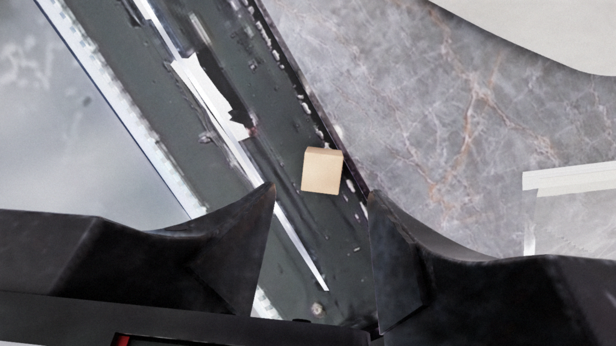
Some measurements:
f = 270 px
(1) Depth estimate for point (422, 73), please. (Unit: inches) Leave out the unit.
Solution: 7.3
(2) What's the distance to point (388, 8) from the camera position? (Unit: inches) Leave out the unit.
Solution: 7.0
(3) Please compute the straight-line distance between point (26, 328) and point (432, 212). (Unit: inches) Leave out the unit.
Solution: 8.6
